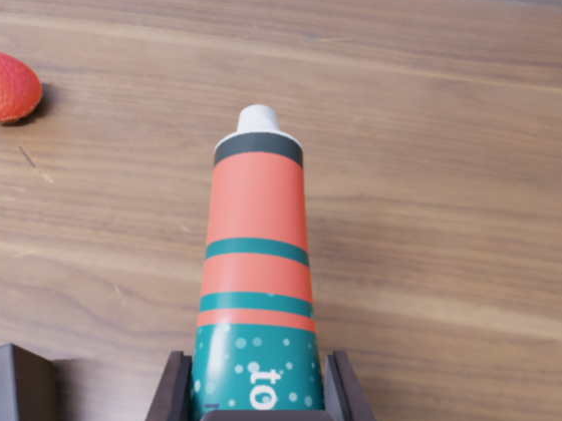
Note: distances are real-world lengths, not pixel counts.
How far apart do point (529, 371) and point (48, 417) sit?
0.796ft

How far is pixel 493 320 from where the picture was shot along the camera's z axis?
0.869ft

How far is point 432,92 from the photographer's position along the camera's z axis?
33.7 centimetres

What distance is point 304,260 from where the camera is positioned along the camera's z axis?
0.170 m

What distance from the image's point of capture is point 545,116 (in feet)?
1.092

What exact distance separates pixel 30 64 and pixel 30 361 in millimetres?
219

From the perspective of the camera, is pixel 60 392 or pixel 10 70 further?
pixel 10 70

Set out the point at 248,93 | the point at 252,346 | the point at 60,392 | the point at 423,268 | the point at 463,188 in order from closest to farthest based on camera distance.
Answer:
the point at 252,346 → the point at 60,392 → the point at 423,268 → the point at 463,188 → the point at 248,93

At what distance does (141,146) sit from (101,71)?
0.234ft

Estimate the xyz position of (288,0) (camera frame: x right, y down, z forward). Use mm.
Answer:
(5, -160, 371)

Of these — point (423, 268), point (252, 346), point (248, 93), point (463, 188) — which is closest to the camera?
point (252, 346)

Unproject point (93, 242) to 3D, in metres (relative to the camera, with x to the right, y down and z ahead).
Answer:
(-0.110, 0.019, 0.270)

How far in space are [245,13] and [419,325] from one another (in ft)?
0.837

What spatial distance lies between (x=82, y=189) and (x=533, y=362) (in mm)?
273

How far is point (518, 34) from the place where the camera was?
36.7 cm

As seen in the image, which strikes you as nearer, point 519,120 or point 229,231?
point 229,231

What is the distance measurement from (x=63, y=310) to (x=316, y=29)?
26.1cm

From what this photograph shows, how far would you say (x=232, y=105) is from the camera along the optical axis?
322mm

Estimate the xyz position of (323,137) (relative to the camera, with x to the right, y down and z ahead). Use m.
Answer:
(0.027, -0.047, 0.314)

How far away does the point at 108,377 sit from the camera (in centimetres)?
23.6

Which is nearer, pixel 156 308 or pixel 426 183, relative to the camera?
pixel 156 308

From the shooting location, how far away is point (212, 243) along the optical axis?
0.161 meters

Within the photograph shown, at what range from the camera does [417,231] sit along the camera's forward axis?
287mm
